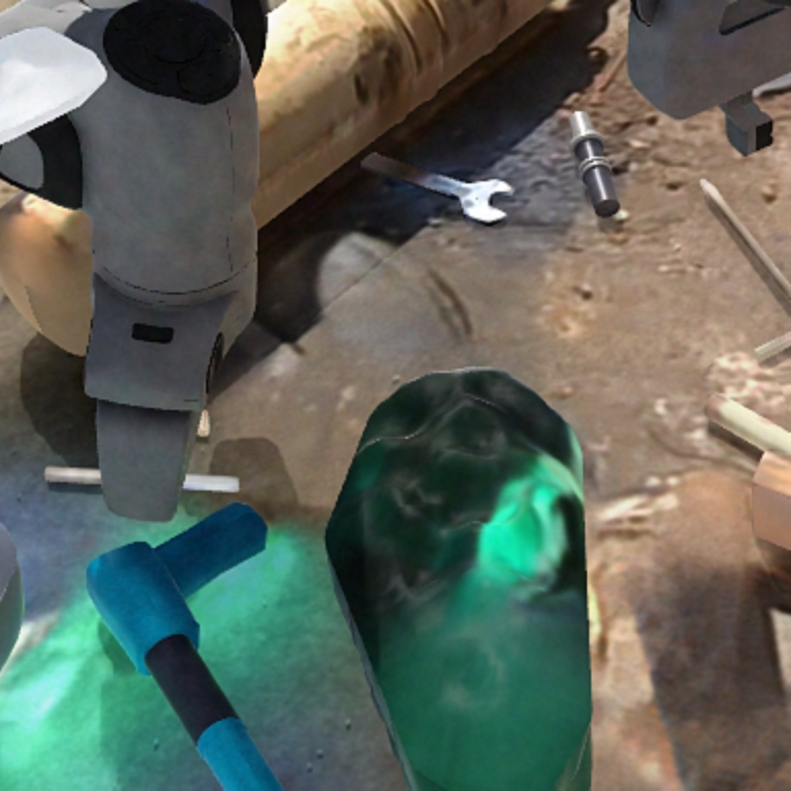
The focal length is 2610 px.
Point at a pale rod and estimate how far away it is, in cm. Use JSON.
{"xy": [742, 421], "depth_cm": 147.3}
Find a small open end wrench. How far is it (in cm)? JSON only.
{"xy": [478, 211], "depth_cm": 163.7}
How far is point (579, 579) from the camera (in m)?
1.32
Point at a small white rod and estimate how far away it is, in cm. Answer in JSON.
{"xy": [231, 487], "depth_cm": 150.1}
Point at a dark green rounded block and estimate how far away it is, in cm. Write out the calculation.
Position in the image: (497, 604)
Endpoints: (334, 587), (586, 576)
Size in pixels = √((586 − 334)² + (587 − 576)²) = 252 px
Actual size ≈ 12.9 cm
Depth = focal length × actual size / size in pixels = 2610 × 12.9 / 252 = 133.6 cm
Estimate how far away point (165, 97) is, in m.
1.27
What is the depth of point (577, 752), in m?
1.26
